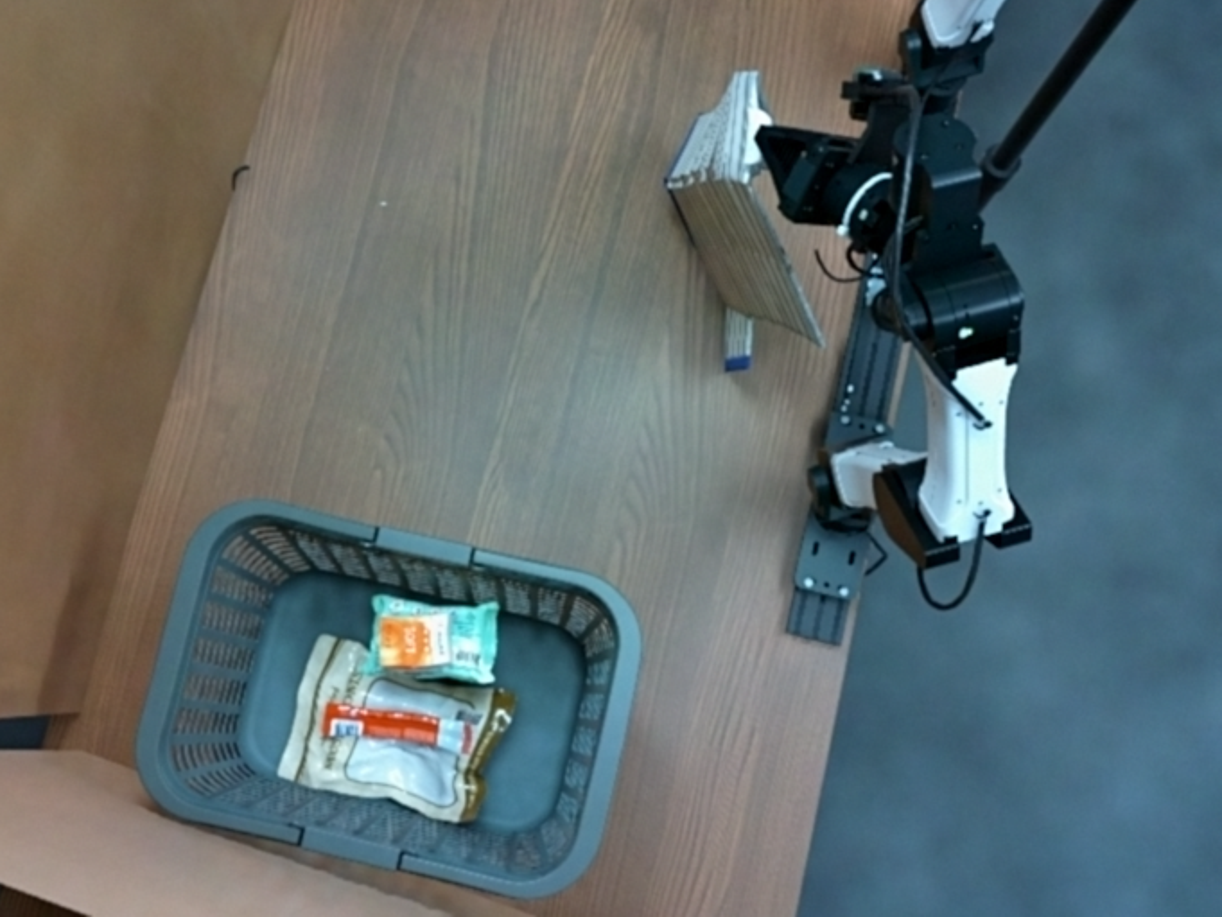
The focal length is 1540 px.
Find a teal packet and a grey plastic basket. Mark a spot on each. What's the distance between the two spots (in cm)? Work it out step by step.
Teal packet: pixel (465, 646), depth: about 155.6 cm
Grey plastic basket: pixel (332, 600), depth: about 167.8 cm
Offset across the image: about 15.3 cm
Depth offset = 167.8 - 155.6 = 12.2 cm
Total distance = sqrt(offset across the image^2 + depth offset^2) = sqrt(15.3^2 + 12.2^2) = 19.6 cm
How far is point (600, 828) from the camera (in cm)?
138.0
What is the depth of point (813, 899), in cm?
233.2
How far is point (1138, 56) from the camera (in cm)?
260.3
